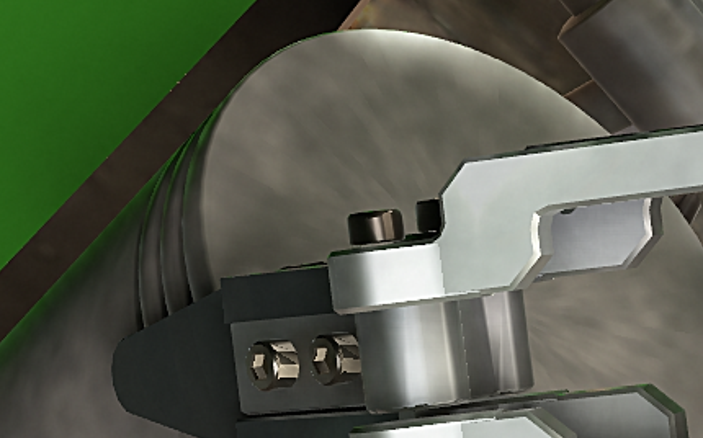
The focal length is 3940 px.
The distance between the lens and the shift fork rod located at (700,38) is 60.0 centimeters.
Between the surface at (339,35) and the surface at (540,257), the one that lies farther from the camera is the surface at (339,35).
The camera is separated from the surface at (568,25) by 60.4 centimeters.
